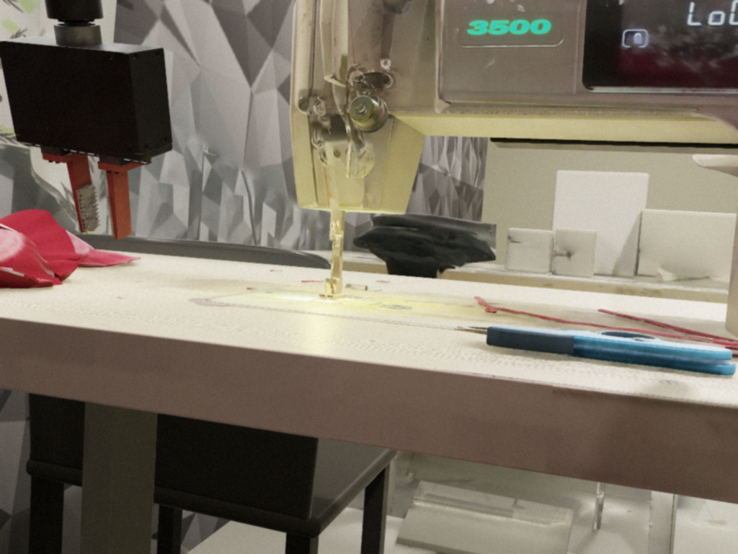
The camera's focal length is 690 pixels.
Which one is less deep in the scene, pixel (458, 8) or the blue thread snips at (664, 354)? Answer in a sentence. Of pixel (458, 8) and the blue thread snips at (664, 354), nearest the camera position is the blue thread snips at (664, 354).
Does the long red fabric strip at (483, 303) fall at a range of less than 50 in from the camera? (yes/no) yes
Which has the larger depth value, pixel (384, 417) or pixel (178, 500)? Answer in a sentence. Between pixel (178, 500) and pixel (384, 417), the one that lies farther from the camera is pixel (178, 500).
Need to know if pixel (288, 10) is further from the camera than pixel (501, 289). (yes/no) yes
How far off is pixel (499, 519) from whoever took this picture? Round it. Tell me briefly. The depth of pixel (499, 519) is 74 in.
distance from camera to pixel (100, 191)? Round it. Tell me briefly. The depth of pixel (100, 191) is 49 in.
